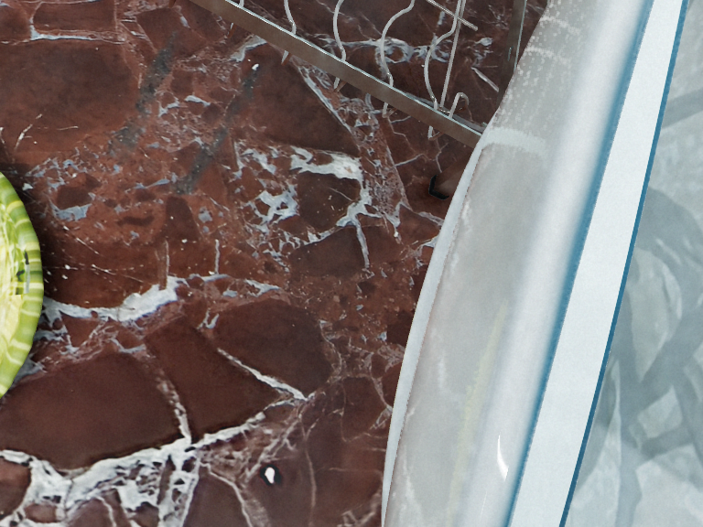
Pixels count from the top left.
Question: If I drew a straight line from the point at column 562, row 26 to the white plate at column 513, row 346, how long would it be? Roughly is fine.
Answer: Around 0.04 m.

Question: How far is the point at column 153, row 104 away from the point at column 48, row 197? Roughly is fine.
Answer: Around 0.08 m.

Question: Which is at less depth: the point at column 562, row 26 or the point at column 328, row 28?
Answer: The point at column 562, row 26.

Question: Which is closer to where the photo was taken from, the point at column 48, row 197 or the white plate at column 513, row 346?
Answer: The white plate at column 513, row 346.

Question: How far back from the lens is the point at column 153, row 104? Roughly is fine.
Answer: Around 0.38 m.

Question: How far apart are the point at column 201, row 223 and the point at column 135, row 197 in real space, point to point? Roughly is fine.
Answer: Around 0.04 m.

